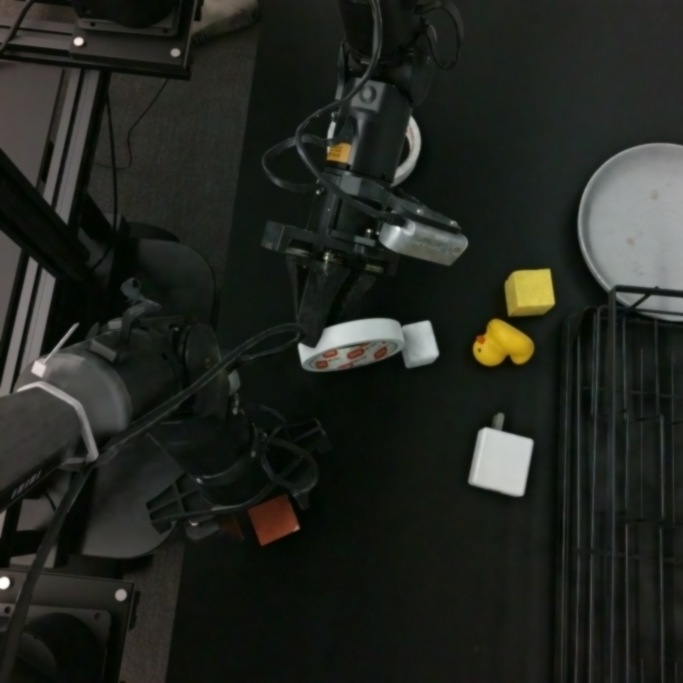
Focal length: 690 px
Input: quick q: the black dish rack @ x=609, y=609 farther from cam than the spot at x=185, y=445?
Output: Yep.
Input: How far apart are the yellow cube @ x=523, y=291 and the yellow rubber duck @ x=491, y=355 in real space, point to point?
Output: 67 millimeters.
Input: Is the yellow rubber duck @ x=491, y=355 in front of the spot at x=261, y=39, as seen from the camera?
Output: Yep.
Input: From where this photo was taken, how far away is the spot at x=389, y=344?
Output: 621 millimeters.
Input: Please tell me the depth of the orange-red cube @ x=275, y=511 as seen from the camera.
Output: 581 millimeters.
Input: What is the true 3D distance from the white charger @ x=497, y=455 to the black dish rack @ x=609, y=609?
Output: 159 millimeters.
Input: From where this photo was taken, how far away is the white cube @ x=421, y=345?
Output: 621 millimeters.
